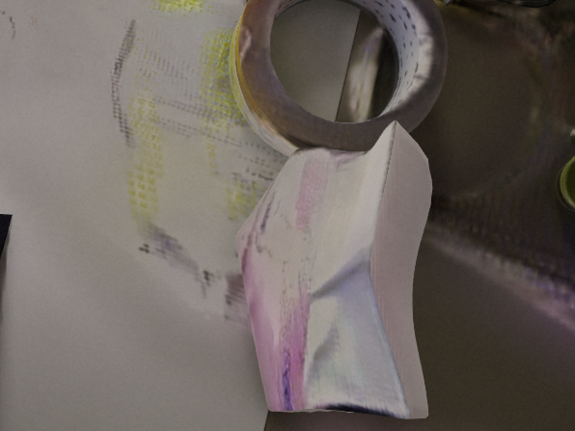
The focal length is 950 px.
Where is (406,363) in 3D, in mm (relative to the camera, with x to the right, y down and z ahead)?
(48, 60, 383)

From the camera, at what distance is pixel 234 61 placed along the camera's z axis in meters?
0.500

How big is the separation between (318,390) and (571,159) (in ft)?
0.710

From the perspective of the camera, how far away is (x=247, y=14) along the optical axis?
0.483m

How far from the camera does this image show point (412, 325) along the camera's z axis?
1.338 ft

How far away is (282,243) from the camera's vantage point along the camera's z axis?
46.8 cm

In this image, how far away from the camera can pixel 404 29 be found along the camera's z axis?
0.513 m

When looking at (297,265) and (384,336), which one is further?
(297,265)

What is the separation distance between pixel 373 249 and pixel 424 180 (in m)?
0.048

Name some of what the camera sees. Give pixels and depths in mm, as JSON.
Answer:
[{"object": "black cable", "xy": [533, 4], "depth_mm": 529}]

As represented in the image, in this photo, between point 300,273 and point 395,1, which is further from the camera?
point 395,1

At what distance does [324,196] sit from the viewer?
1.450ft

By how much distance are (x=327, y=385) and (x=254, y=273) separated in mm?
100

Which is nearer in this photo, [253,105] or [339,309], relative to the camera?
[339,309]

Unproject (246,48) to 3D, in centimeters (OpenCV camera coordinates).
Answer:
(-2.1, -8.5, 48.1)

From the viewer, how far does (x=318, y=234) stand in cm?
43.2

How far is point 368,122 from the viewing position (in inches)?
19.25
